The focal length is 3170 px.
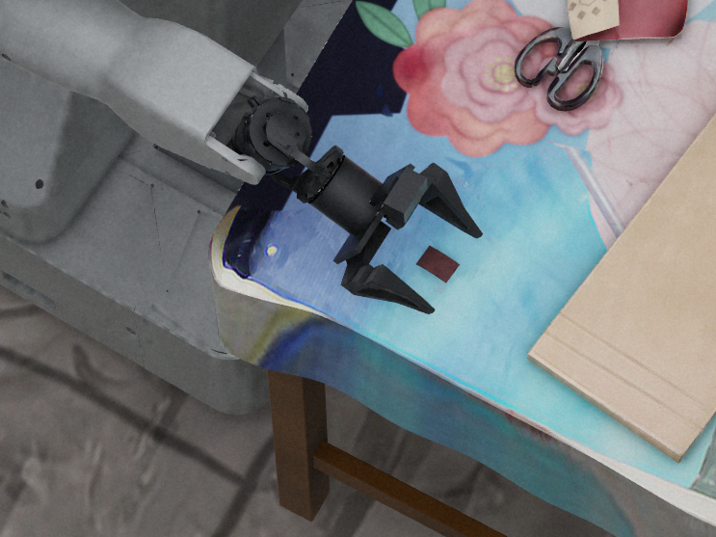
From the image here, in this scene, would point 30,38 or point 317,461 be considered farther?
point 317,461

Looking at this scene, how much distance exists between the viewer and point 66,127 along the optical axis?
3.595 metres

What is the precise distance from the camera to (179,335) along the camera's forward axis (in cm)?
366.3

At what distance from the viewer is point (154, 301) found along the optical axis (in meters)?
3.679

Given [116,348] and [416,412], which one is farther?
[116,348]

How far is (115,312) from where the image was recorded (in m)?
3.721

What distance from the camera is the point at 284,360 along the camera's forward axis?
10.534 feet

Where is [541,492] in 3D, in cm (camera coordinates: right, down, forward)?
(18.4, 22.4, 317.8)

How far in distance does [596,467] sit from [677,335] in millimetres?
151

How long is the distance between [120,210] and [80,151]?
4.75 inches

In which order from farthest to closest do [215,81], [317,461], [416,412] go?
1. [317,461]
2. [416,412]
3. [215,81]

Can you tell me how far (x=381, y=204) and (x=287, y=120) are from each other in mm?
120

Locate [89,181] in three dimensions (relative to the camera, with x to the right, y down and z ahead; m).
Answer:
(-0.314, -0.101, 3.700)

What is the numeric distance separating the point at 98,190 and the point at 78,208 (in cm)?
3.6

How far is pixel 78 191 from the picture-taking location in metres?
3.683

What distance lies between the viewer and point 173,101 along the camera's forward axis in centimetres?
295.5

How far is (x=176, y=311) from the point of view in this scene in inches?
144.64
